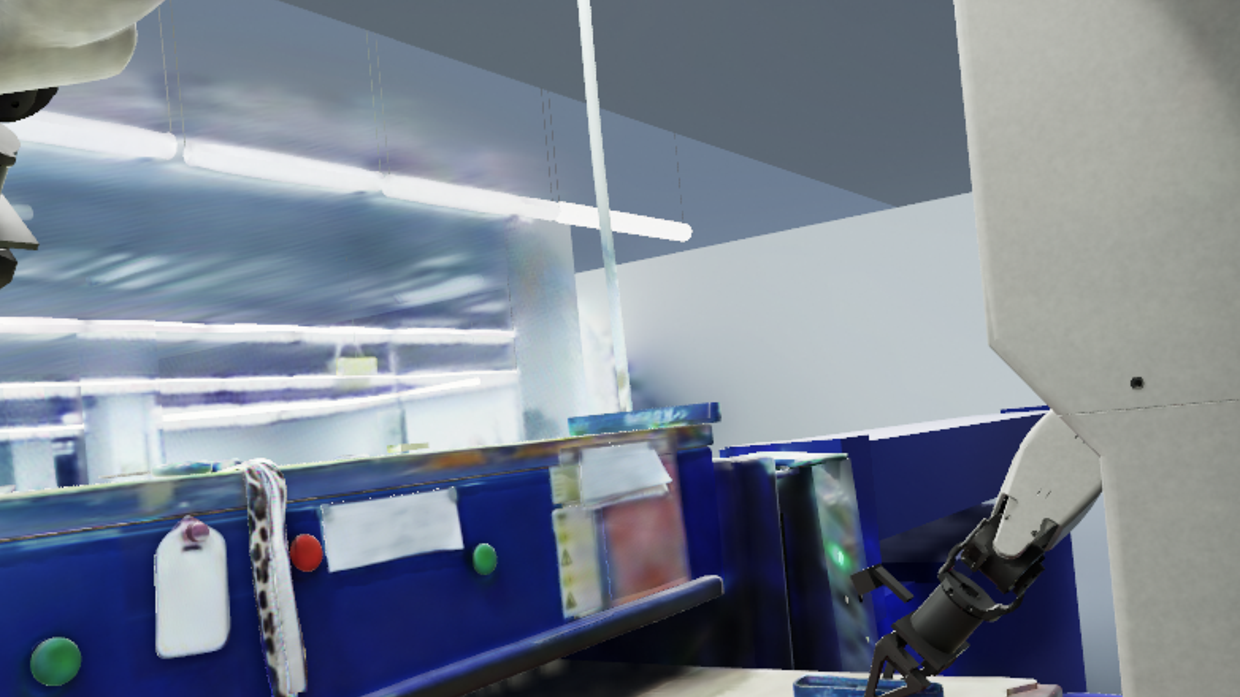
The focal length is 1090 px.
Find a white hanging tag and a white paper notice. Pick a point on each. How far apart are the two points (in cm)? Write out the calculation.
White hanging tag: pixel (183, 601), depth ≈ 89.3 cm
White paper notice: pixel (390, 533), depth ≈ 110.0 cm
Difference in the image plane ≈ 13.6 cm
Depth difference = 110.0 − 89.3 = 20.7 cm
Total distance = √(difference in the image plane² + depth difference²) = √(13.6² + 20.7²) = 24.8 cm
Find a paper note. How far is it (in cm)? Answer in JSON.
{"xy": [604, 474], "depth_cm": 140.9}
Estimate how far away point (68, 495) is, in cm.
82.9
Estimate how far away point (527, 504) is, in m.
1.290
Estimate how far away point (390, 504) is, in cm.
110.4
